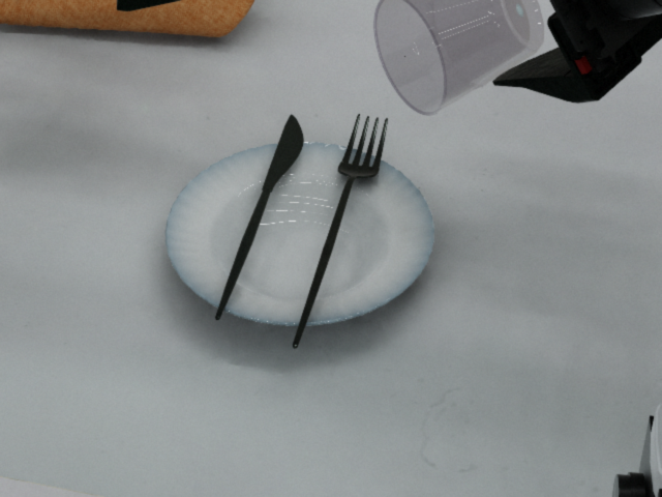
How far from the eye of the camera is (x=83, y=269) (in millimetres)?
1178

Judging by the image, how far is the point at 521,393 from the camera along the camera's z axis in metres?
1.095

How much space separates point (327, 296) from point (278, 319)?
66mm

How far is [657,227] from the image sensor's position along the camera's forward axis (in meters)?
1.209

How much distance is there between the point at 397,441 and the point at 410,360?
69 mm

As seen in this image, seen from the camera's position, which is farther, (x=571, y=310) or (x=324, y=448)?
(x=571, y=310)

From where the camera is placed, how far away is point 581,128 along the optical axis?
1.288m

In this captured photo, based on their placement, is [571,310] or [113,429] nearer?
[113,429]

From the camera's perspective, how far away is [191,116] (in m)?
1.299

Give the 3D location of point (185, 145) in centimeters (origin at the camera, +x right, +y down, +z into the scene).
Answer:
(-10.8, -7.7, 127.5)

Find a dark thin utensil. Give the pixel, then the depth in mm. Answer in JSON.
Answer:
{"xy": [358, 172], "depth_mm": 1191}

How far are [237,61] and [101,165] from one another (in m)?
0.157

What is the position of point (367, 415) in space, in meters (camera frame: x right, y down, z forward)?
(0.023, 0.106, 1.082)

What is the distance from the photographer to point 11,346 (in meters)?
1.126

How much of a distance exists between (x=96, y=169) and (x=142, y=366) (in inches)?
7.93

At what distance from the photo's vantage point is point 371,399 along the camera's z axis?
1.092m

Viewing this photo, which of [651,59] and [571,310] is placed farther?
[651,59]

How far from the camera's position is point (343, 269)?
1.170m
